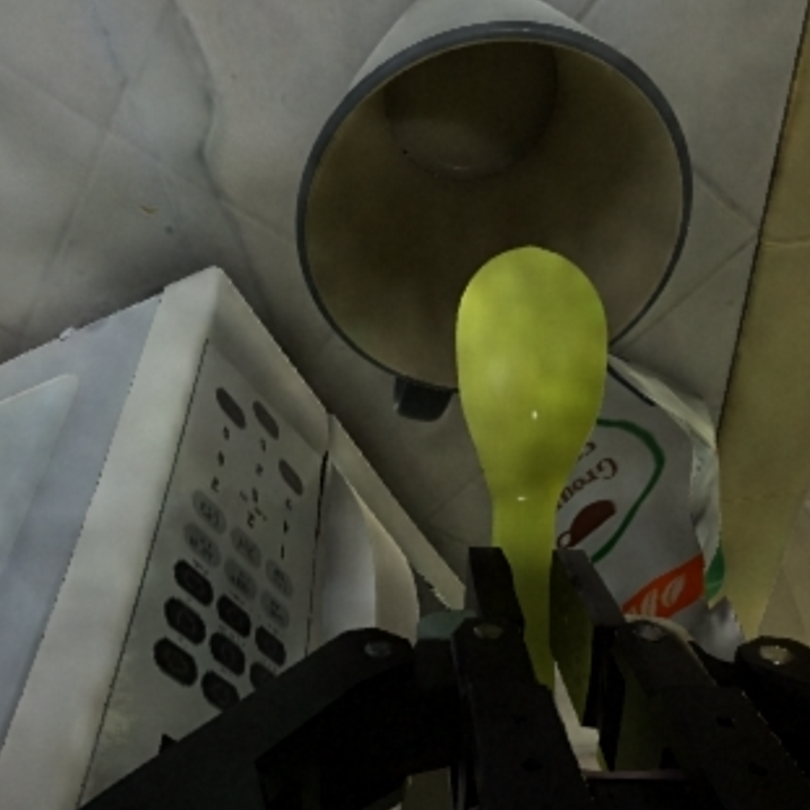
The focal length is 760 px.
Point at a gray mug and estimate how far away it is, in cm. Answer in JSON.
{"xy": [509, 118], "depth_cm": 25.5}
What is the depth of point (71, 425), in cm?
25.1
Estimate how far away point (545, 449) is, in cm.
16.4
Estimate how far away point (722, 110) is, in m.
0.259
